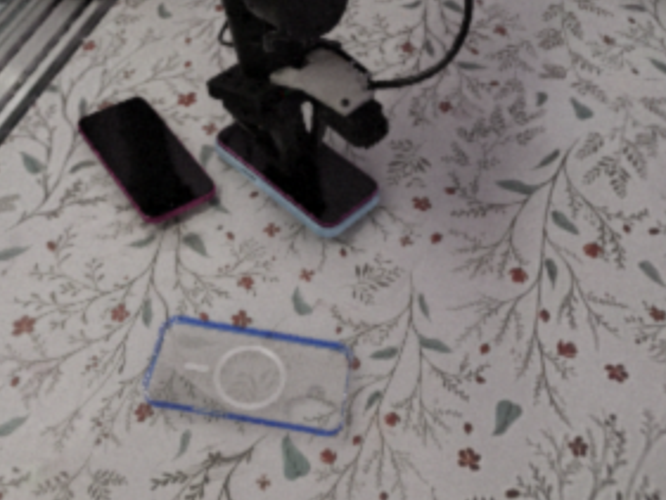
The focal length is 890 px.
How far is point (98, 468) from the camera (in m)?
0.620
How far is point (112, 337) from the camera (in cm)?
68.8
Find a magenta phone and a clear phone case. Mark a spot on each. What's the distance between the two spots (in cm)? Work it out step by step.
Magenta phone: at (122, 129), depth ≈ 81.9 cm
Clear phone case: at (221, 368), depth ≈ 67.0 cm
Offset across the image ≈ 21.8 cm
Depth offset = 81.9 - 67.0 = 14.9 cm
Distance = √(offset across the image² + depth offset²) = √(21.8² + 14.9²) = 26.4 cm
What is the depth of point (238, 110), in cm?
70.5
